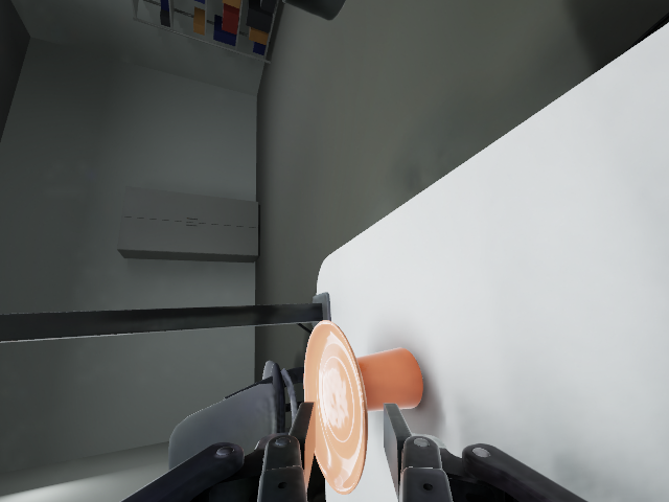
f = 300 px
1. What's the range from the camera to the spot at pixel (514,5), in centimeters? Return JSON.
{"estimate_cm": 86.3}
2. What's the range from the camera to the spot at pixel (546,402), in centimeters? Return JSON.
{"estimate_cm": 12.7}
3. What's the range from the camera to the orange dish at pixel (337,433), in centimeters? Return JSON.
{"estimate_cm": 19.0}
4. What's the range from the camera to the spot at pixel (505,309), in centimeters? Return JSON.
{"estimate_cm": 14.7}
